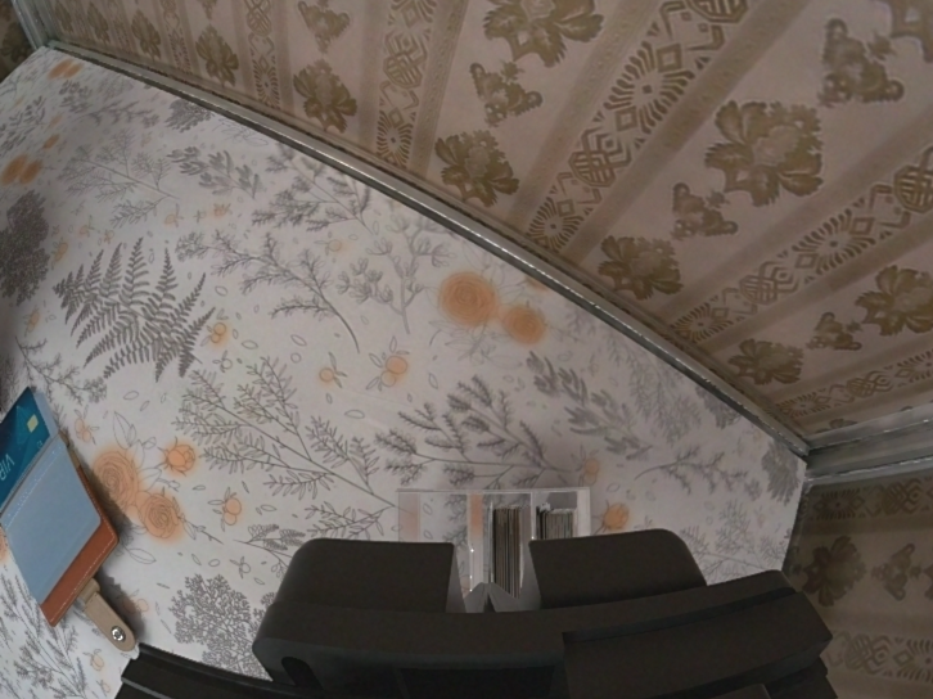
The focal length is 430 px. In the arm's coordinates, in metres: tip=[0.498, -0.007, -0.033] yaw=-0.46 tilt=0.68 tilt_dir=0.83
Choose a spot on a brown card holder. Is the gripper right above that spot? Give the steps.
Brown card holder: pixel (52, 512)
Going straight down, the gripper lands at: (457, 563)
Gap right in the image ≈ -0.263 m
Gap up in the image ≈ 0.001 m
Image right, in the arm's axes = (cos(yaw), sin(yaw)) = (cos(-0.46), sin(-0.46)) = (0.896, -0.444)
Image up, in the arm's axes = (-sin(yaw), cos(yaw)) = (0.444, 0.896)
Move = gap right × image right + gap up × image up = -0.263 × (0.896, -0.444) + 0.001 × (0.444, 0.896) = (-0.235, 0.118) m
Target = tip + move = (0.498, -0.007) + (-0.235, 0.118) = (0.263, 0.111) m
Distance to move = √((-0.235)² + 0.118²) = 0.263 m
Lined up (within 0.02 m)? 0.263 ≥ 0.02, so no
